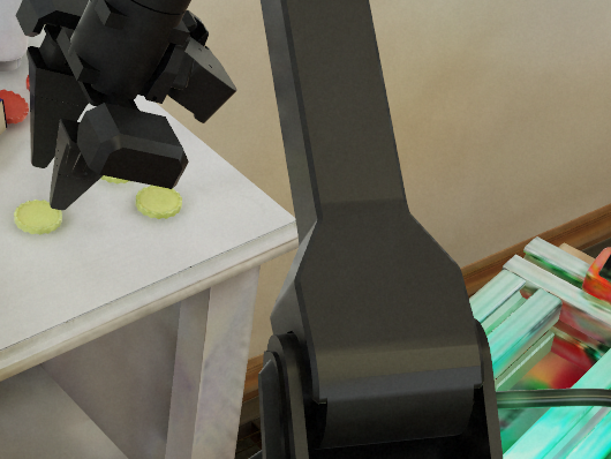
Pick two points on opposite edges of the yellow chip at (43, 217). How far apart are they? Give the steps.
Actual span: about 3.2 cm
Endpoints: (14, 217), (62, 217)
Span in pixels = 62 - 14 = 48 px
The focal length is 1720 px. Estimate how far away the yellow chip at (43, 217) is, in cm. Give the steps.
Distance = focal length * actual span / span in pixels = 1720 * 3.2 / 48 = 114.7 cm
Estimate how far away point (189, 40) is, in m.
1.075
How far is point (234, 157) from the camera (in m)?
1.727
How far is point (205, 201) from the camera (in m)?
1.182
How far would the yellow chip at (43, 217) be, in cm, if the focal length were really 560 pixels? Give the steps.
Distance = focal length * actual span / span in pixels = 560 * 3.2 / 48 = 37.3 cm
